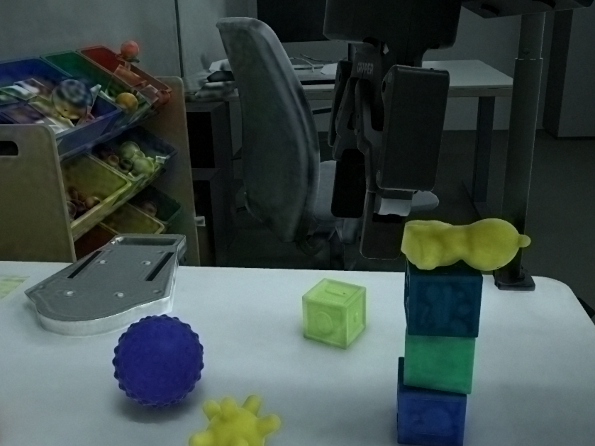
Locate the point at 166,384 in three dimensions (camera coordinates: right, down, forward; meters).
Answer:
(-0.117, 0.144, 0.524)

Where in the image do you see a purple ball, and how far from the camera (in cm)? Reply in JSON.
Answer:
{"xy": [156, 347], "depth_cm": 52.4}

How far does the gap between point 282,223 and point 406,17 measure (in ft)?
5.50

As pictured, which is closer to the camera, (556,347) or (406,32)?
(406,32)

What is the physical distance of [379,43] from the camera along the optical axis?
318 millimetres

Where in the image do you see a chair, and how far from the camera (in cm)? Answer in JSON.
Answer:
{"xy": [264, 93], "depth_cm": 190.9}

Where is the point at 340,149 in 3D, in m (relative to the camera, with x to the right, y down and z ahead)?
(0.028, -0.049, 0.396)

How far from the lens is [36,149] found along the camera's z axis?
1206 mm

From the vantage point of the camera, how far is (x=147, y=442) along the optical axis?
0.52m

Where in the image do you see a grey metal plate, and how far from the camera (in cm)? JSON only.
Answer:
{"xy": [113, 290], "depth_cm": 75.2}

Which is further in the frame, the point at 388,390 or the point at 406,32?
the point at 388,390

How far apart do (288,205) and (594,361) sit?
1383mm

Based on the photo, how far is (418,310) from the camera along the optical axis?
0.46 metres

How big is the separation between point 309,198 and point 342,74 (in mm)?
1491

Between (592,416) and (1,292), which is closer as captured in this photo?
(592,416)

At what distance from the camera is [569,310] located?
71.9 cm

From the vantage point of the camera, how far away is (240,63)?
196.5cm

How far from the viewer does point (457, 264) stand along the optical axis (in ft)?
1.55

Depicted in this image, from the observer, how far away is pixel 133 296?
735mm

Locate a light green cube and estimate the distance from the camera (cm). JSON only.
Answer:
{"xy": [330, 306], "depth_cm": 63.9}

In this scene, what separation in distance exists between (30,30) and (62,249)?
3.099 feet
